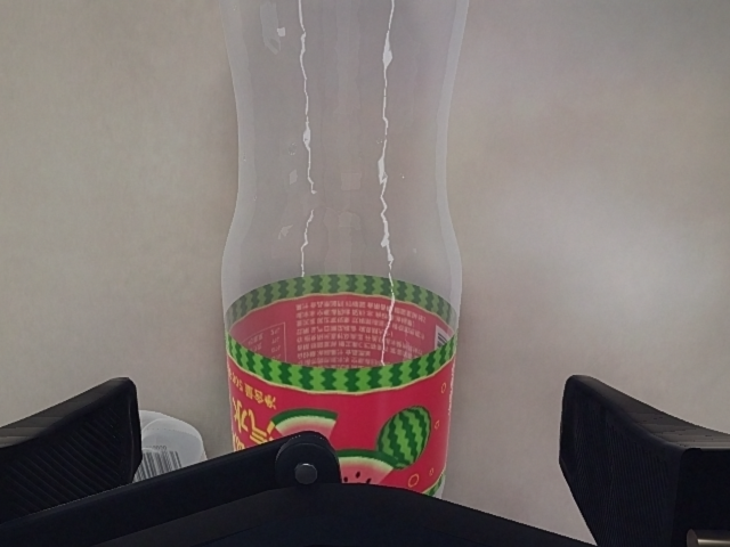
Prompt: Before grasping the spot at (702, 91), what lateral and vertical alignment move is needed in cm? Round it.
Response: 9 cm to the right; 7 cm up

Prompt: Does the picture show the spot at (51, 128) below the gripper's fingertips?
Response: No

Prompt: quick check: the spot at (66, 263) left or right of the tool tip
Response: Left

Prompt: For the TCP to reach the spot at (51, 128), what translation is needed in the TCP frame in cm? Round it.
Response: 9 cm to the left; 6 cm up; 7 cm forward

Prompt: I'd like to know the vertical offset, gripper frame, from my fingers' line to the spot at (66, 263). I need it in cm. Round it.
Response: 2 cm up

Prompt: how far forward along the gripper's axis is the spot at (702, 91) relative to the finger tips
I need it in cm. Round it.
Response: 5 cm

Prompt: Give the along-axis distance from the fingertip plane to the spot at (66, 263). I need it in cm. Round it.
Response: 8 cm

